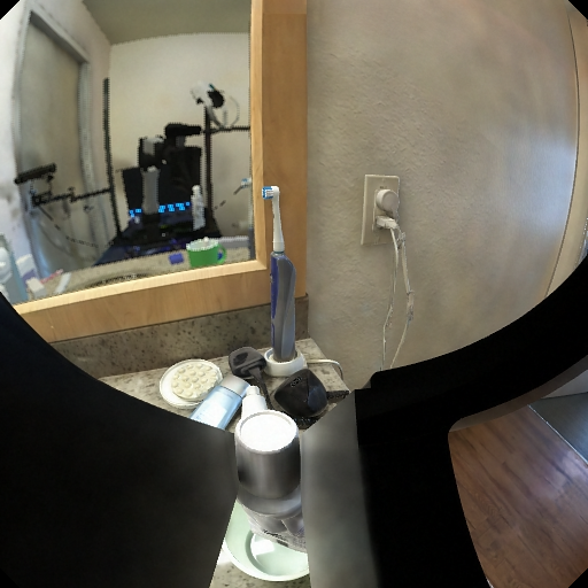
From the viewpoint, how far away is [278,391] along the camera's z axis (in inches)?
12.55

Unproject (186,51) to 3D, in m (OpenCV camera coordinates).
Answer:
(-0.127, -0.287, 0.221)

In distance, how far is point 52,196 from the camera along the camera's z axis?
0.237 m

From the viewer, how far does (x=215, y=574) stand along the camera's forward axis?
14.5 cm

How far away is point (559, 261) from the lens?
32.89 inches

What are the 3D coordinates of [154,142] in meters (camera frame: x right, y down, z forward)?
(-0.164, -0.178, 0.264)

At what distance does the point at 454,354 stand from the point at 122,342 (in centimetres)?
42.2

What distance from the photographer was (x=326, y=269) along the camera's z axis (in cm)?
43.5

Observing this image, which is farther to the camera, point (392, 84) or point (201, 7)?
point (392, 84)

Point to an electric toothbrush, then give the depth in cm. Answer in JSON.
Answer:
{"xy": [283, 332], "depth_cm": 35.2}

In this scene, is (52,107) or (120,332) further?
(120,332)

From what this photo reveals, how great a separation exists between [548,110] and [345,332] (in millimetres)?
953

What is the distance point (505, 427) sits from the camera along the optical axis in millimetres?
1059

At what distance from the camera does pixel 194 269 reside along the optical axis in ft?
1.150

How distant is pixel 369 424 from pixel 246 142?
1.128 ft

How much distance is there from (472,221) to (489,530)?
1.190m

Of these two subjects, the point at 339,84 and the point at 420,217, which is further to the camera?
the point at 420,217

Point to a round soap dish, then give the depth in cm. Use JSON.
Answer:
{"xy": [165, 378], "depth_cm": 35.4}

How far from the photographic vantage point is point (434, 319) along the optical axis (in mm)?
611
